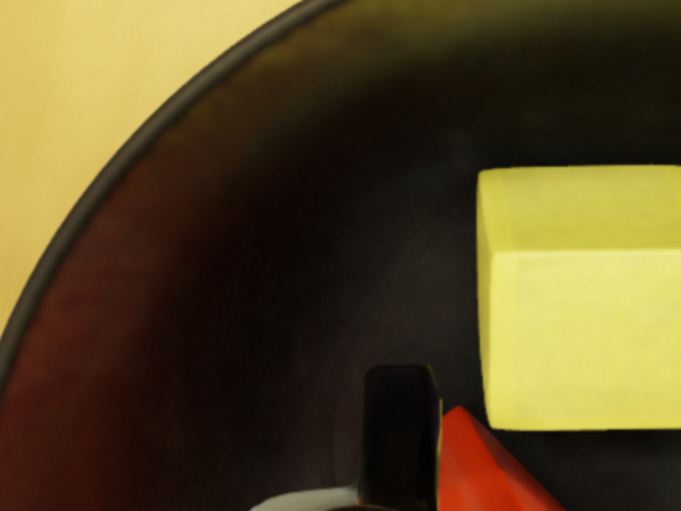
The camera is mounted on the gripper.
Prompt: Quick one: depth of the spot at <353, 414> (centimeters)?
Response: 23.2 centimeters.

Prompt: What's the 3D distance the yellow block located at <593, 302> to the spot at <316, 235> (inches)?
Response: 1.9 inches.

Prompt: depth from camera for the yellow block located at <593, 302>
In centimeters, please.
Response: 19.7 centimeters.

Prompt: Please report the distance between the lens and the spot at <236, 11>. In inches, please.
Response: 8.8 inches.

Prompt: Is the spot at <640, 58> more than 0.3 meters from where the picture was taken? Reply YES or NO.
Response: NO.

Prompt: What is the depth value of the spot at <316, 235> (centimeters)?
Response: 22.2 centimeters.

